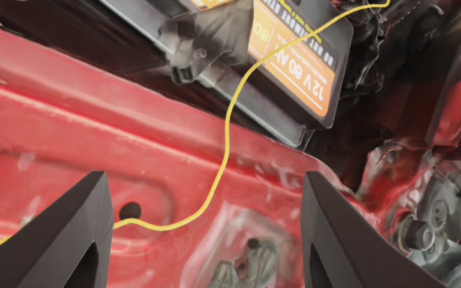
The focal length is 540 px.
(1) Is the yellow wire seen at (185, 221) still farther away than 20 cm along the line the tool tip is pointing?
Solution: No
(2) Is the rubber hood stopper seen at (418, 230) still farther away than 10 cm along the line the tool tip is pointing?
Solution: Yes
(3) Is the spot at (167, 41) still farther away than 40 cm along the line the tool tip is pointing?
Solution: No
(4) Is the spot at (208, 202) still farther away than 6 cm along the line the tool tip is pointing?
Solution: Yes
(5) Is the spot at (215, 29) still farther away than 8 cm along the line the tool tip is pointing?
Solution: Yes
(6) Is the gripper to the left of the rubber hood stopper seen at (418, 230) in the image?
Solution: Yes
